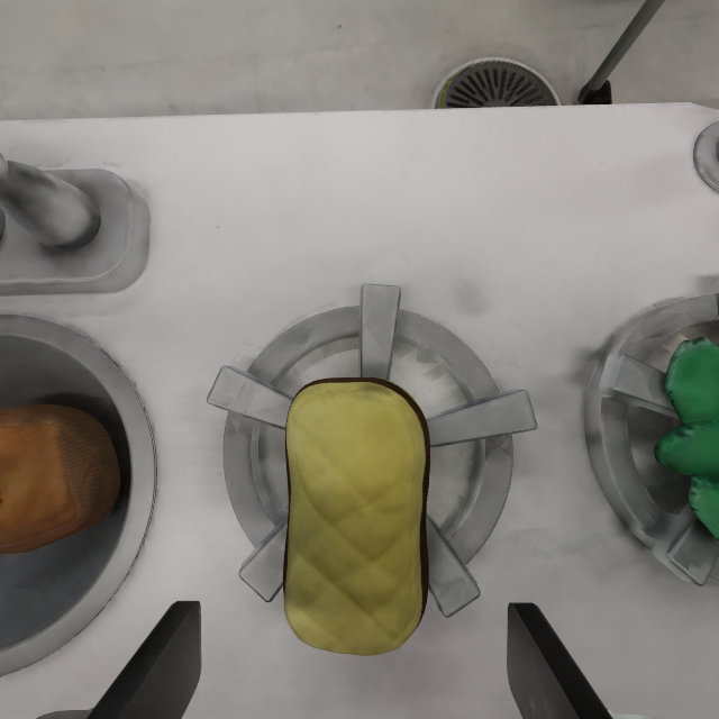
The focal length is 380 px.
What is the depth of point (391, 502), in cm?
11.5
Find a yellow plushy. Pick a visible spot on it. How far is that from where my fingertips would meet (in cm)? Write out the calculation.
Where the fingertips would meet: pixel (358, 612), depth ~ 10.7 cm
Yellow plushy: pixel (333, 556), depth ~ 11.4 cm
Ahead = object depth - fingertip depth = 11.4 - 10.7 = 0.7 cm
Right of the fingertips ~ -0.7 cm
Down from the fingertips ~ -1.2 cm
Distance = sqrt(ahead**2 + right**2 + down**2) = sqrt(0.7**2 + (-0.7)**2 + (-1.2)**2) = 1.6 cm
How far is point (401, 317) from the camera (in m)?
0.179
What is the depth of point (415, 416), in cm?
13.0
